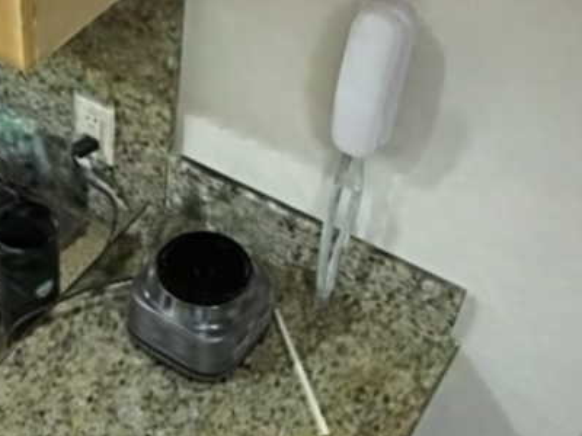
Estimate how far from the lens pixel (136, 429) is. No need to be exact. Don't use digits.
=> Five feet
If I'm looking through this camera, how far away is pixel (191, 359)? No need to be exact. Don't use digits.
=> Five feet
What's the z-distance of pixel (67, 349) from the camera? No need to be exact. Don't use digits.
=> Five feet
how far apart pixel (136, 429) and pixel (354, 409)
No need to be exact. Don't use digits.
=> One foot
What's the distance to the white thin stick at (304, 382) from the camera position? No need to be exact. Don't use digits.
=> Five feet
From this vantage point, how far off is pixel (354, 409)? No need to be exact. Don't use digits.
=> Five feet
